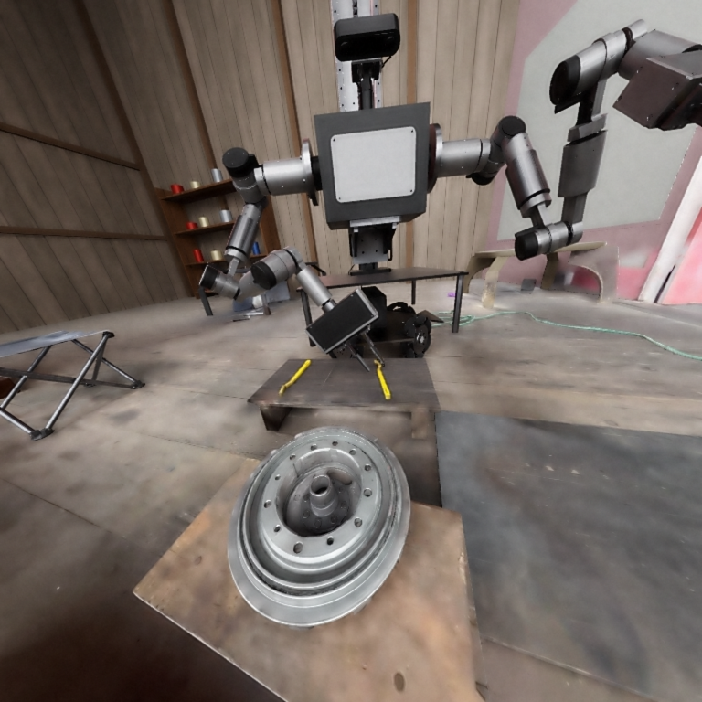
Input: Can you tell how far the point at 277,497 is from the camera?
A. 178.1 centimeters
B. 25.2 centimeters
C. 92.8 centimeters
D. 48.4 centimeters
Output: B
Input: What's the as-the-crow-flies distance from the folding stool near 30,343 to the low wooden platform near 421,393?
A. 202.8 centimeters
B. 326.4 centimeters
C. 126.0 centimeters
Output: C
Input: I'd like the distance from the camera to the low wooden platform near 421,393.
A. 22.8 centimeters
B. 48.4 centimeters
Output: B
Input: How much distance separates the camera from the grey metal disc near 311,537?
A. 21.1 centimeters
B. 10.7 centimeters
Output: A
